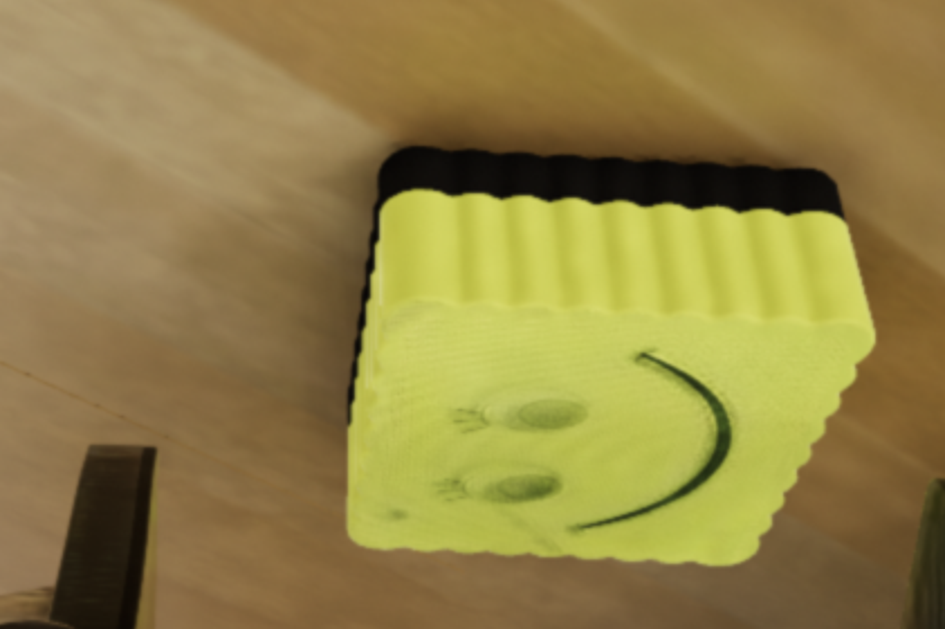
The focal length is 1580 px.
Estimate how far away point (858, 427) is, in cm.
21.1
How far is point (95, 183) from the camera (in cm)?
17.7
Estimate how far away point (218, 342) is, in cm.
20.0
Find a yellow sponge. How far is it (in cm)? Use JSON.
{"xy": [636, 380], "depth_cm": 16.6}
